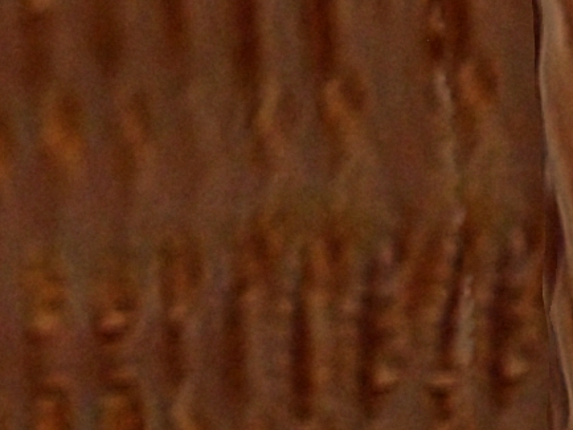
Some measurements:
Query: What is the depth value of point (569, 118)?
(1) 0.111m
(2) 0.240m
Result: 1
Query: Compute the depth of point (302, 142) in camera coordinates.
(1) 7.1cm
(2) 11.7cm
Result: 2
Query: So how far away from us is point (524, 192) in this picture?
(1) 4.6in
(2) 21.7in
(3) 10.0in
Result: 1
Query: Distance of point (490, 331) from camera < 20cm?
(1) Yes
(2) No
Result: 1
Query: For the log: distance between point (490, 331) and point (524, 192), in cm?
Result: 1.1cm
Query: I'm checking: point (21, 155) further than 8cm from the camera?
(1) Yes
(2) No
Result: 1
